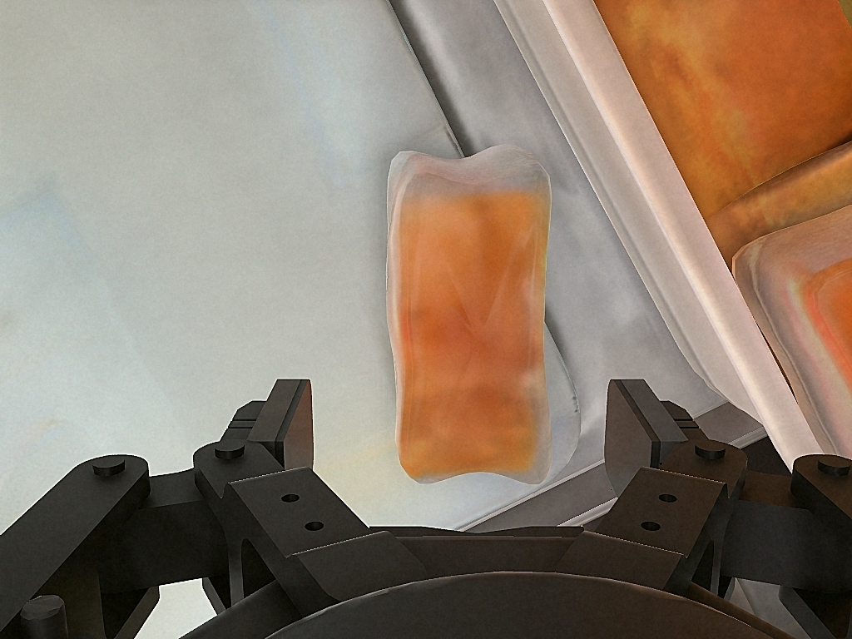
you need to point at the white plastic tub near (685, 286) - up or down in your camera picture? Up
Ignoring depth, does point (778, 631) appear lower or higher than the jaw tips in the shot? Lower
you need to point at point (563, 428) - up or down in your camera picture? Down
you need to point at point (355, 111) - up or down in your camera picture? Up
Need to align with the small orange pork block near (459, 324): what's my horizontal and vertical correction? Right by 0.2 cm, up by 0.8 cm
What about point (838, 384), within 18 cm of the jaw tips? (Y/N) Y
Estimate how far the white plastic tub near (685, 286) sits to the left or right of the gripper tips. Right by 6.9 cm
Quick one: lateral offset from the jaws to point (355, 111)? Left by 2.9 cm
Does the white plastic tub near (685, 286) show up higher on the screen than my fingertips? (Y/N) Y
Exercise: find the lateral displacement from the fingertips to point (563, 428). Right by 3.9 cm
